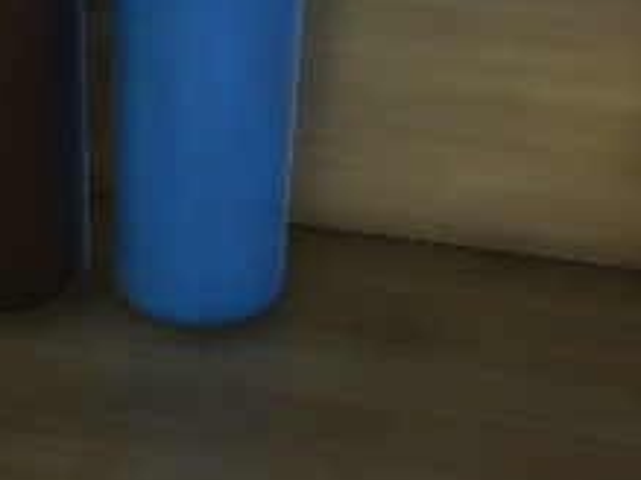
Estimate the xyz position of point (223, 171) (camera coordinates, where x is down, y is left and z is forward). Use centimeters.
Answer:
(-1.4, 2.0, 29.8)

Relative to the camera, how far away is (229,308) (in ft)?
1.041

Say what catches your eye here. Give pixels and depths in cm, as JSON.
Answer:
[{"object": "dark brown bottle", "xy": [4, 19], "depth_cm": 28.0}, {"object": "blue bottle", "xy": [229, 27], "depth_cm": 28.1}]

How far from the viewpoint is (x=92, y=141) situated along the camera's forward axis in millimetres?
360

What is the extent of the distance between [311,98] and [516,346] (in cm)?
7.8

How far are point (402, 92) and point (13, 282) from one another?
0.103 metres

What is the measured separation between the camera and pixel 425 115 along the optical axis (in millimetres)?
343

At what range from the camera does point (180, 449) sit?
0.284m

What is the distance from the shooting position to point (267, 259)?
0.318 metres

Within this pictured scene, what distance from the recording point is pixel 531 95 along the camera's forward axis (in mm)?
336

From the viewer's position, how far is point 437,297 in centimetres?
33.9

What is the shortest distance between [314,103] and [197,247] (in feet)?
0.189

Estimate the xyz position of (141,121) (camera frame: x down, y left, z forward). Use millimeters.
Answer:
(-25, 37, 295)

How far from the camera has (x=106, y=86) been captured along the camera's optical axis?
35.1cm

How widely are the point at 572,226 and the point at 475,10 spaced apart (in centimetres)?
6.1
